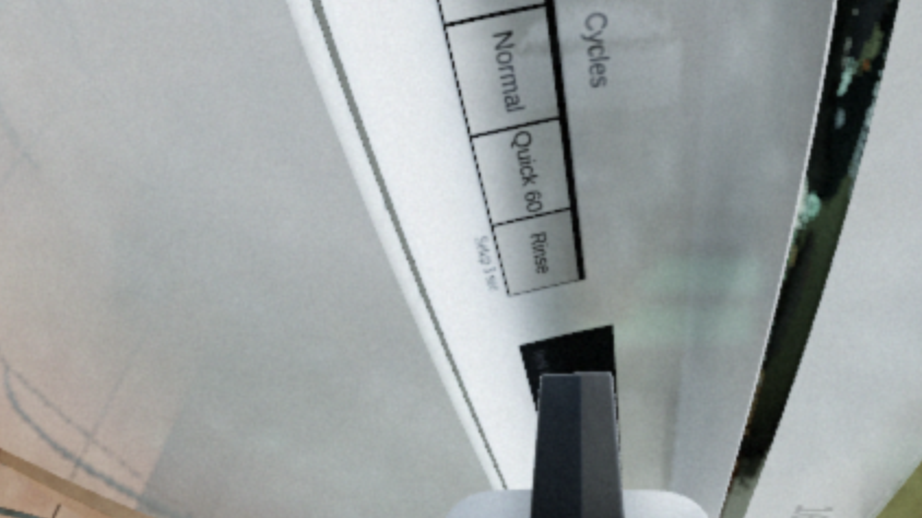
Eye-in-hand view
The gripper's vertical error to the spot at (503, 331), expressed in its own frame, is 0.2 cm up.
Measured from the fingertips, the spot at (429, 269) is 3.8 cm away.
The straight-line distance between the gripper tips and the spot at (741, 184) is 5.0 cm.
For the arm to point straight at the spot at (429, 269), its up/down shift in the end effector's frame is 2.2 cm up.
